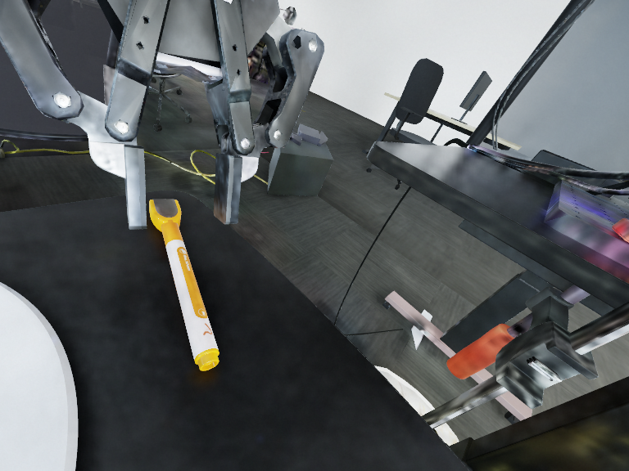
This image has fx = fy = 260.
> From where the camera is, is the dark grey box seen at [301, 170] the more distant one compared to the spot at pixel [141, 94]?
Yes.
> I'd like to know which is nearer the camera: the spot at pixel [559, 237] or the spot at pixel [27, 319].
The spot at pixel [27, 319].
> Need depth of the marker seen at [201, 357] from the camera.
~10.0 centimeters.
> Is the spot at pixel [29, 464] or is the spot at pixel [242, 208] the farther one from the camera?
The spot at pixel [242, 208].
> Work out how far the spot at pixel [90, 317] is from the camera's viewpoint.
~9.9 centimeters.
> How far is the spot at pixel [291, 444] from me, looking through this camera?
~10.0 centimeters.
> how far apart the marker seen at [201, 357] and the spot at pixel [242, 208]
~144.0 centimeters.
